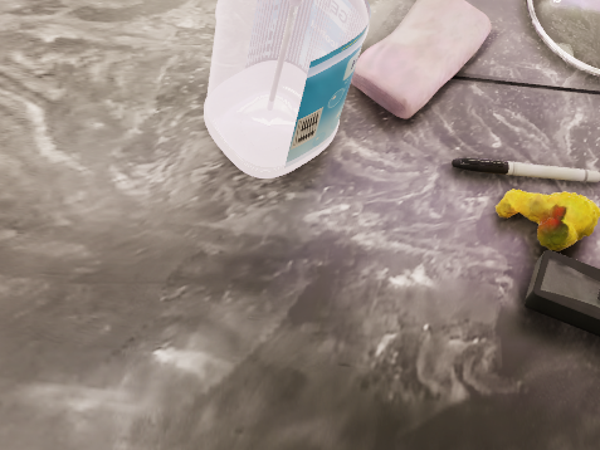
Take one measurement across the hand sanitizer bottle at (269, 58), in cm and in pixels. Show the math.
Physical span ~ 11.9 cm
Endpoints: (212, 49), (353, 72)
Span in pixels = sqrt((353 - 212)**2 + (72 - 49)**2) = 143 px
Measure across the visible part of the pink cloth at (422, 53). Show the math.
Physical span ~ 7.2 cm
Endpoints: (397, 27), (448, 79)
Span in pixels = sqrt((448 - 397)**2 + (79 - 27)**2) = 73 px
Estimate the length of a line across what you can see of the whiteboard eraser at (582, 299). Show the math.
Physical span ~ 5.4 cm
Endpoints: (572, 326), (595, 267)
Span in pixels = sqrt((595 - 572)**2 + (326 - 267)**2) = 63 px
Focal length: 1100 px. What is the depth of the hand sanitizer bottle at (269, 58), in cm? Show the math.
Distance from the camera = focal length * physical span / span in pixels = 1100 * 11.9 / 143 = 91.5 cm
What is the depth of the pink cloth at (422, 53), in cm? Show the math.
Distance from the camera = focal length * physical span / span in pixels = 1100 * 7.2 / 73 = 108.5 cm
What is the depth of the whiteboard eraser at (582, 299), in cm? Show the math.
Distance from the camera = focal length * physical span / span in pixels = 1100 * 5.4 / 63 = 94.3 cm
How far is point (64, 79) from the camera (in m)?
1.07
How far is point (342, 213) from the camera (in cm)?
99.3
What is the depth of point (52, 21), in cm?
110.3
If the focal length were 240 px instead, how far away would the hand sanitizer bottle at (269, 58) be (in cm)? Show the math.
Distance from the camera = focal length * physical span / span in pixels = 240 * 11.9 / 143 = 20.0 cm
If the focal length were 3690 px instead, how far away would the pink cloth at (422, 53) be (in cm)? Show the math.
Distance from the camera = focal length * physical span / span in pixels = 3690 * 7.2 / 73 = 363.9 cm
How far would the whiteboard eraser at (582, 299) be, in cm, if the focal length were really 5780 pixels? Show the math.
Distance from the camera = focal length * physical span / span in pixels = 5780 * 5.4 / 63 = 495.4 cm
